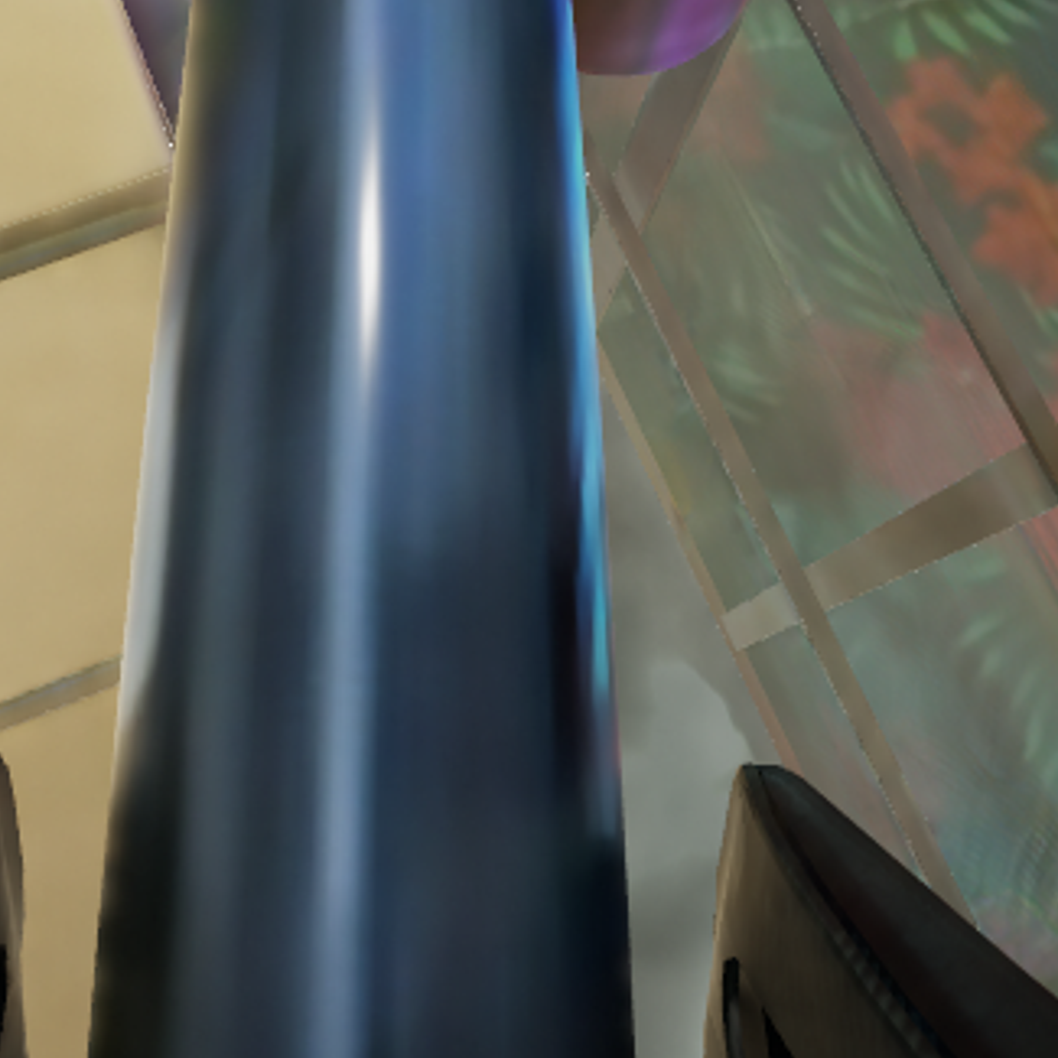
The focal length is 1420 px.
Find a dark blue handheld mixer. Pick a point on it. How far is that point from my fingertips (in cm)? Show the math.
Where the fingertips would meet: at (361, 844), depth: about 9.5 cm
Dark blue handheld mixer: at (385, 499), depth: about 8.3 cm
Ahead = object depth - fingertip depth = 8.3 - 9.5 = -1.2 cm
Right of the fingertips: about 0.2 cm
Down from the fingertips: about -2.4 cm
Straight-line distance = sqrt(ahead^2 + right^2 + down^2) = sqrt((-1.2)^2 + 0.2^2 + (-2.4)^2) = 2.7 cm
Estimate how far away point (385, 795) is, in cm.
7.7
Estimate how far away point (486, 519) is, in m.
0.083
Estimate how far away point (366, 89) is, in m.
0.092
